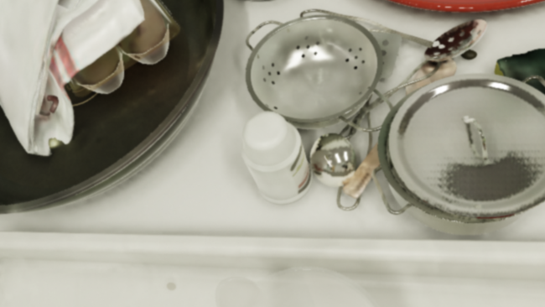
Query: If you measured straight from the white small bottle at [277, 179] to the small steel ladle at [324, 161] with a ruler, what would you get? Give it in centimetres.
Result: Around 3.7 centimeters.
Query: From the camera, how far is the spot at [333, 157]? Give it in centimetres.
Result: It's roughly 36.5 centimeters from the lens.
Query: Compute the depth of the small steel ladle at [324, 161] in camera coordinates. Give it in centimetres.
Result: Depth: 36.8 centimeters.
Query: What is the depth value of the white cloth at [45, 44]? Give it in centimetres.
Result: Close to 39.5 centimeters.
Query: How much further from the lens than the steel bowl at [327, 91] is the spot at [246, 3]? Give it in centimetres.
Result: The spot at [246, 3] is 7.7 centimeters farther back.
